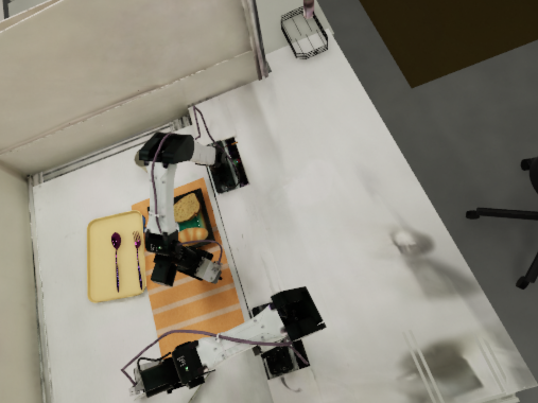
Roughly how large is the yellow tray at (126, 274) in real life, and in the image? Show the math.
Physical span ≈ 31.2 cm
Opposite edges: (112, 214), (117, 298)
Span in pixels = √((117 − 112)² + (298 − 214)²) = 84 px
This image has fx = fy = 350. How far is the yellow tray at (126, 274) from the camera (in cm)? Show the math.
Distance from the camera = focal length × physical span ÷ span in pixels = 350 × 31.2 ÷ 84 = 130.0 cm
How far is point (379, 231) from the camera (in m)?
1.077
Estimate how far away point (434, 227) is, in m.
1.044
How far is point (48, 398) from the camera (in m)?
1.182
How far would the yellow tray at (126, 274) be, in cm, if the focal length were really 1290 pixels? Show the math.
Distance from the camera = focal length × physical span ÷ span in pixels = 1290 × 31.2 ÷ 84 = 479.1 cm
